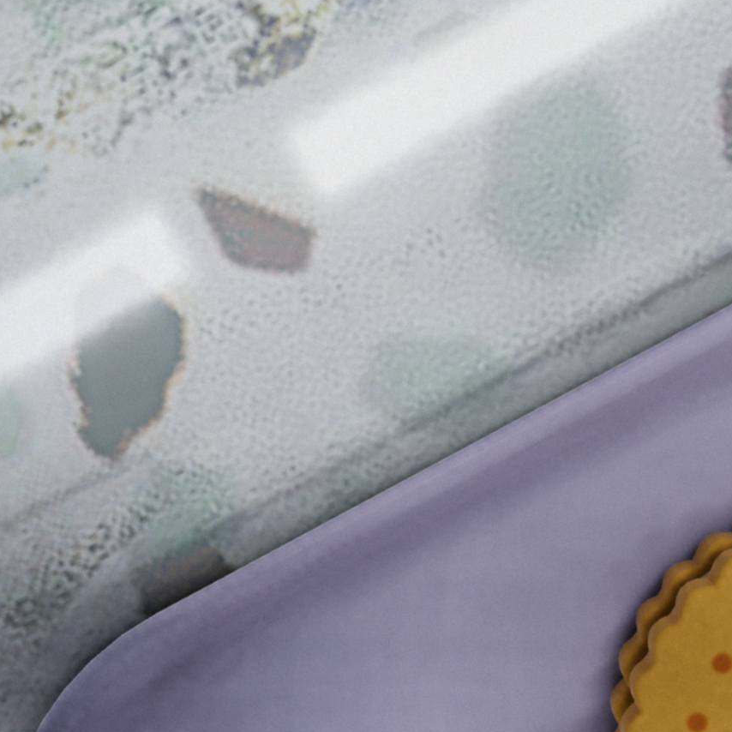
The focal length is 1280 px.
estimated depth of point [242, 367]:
13.7 cm.
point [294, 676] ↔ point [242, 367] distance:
3.4 cm.
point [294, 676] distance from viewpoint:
13.6 cm.
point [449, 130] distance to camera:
13.4 cm.
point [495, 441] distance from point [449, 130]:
3.4 cm.
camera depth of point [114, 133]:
13.5 cm.
